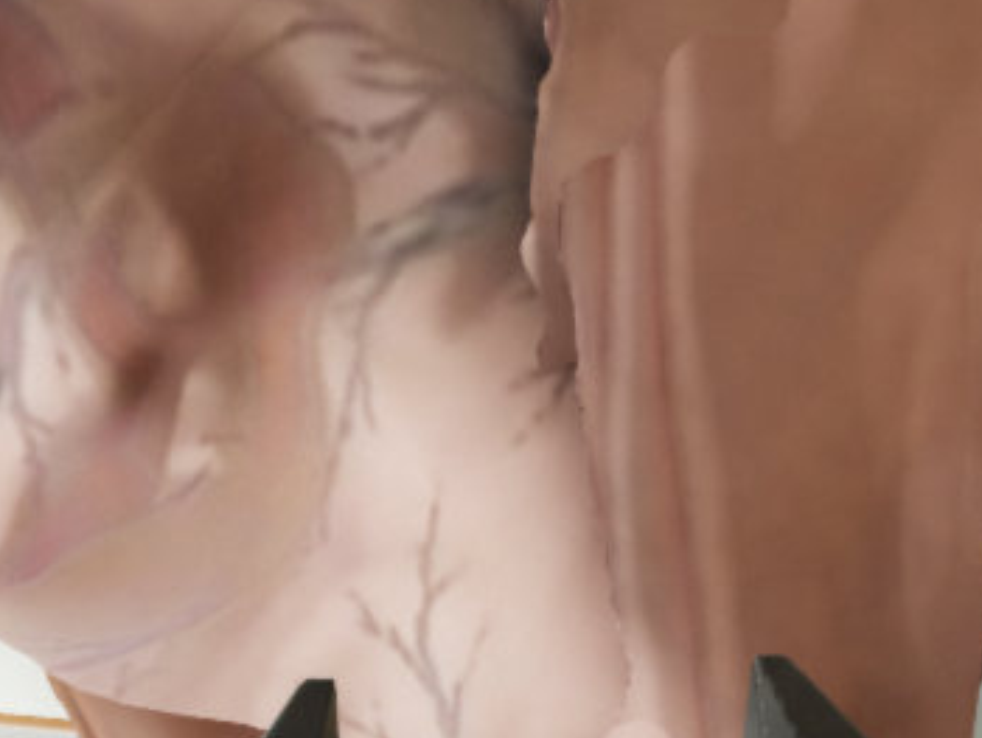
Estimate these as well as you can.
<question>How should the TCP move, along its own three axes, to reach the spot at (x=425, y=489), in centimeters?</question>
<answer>left 1.3, down 4.1 and forward 8.9</answer>
